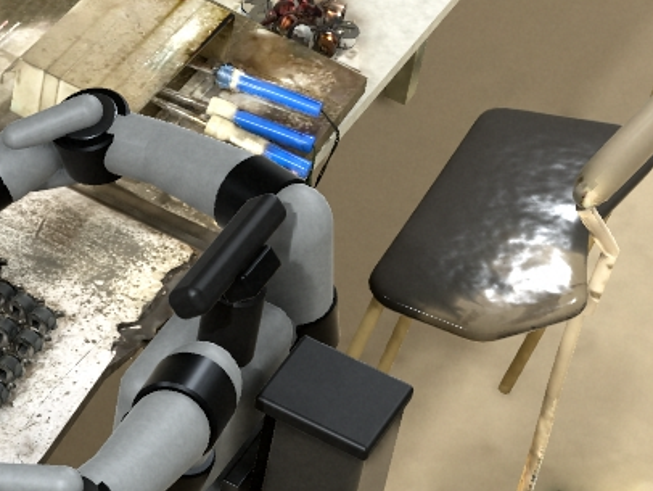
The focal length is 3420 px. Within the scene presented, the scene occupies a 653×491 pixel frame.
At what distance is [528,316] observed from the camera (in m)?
4.439

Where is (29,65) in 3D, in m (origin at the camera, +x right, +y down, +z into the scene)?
(-0.355, -0.216, 4.088)

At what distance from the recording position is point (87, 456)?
495.0 centimetres

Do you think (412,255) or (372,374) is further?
(412,255)

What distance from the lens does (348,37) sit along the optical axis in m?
4.358

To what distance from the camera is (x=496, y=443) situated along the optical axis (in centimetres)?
509.6

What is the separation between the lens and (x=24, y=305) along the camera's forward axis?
390.7 centimetres

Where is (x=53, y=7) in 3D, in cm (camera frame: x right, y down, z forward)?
(-34.4, -30.0, 430.6)

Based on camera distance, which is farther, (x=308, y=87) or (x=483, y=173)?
(x=483, y=173)

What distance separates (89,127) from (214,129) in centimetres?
57.7

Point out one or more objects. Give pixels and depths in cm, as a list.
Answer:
- blue soldering iron [251,87]: 422.1 cm
- chair [468,231]: 453.2 cm

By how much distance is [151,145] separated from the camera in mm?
3549

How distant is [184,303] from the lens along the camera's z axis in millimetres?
3290

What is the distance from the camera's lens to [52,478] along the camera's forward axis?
3067 mm

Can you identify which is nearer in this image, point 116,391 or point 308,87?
point 308,87

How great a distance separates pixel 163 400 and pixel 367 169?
7.572 ft

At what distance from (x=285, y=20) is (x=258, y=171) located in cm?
89.5

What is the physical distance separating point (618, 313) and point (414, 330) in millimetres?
337
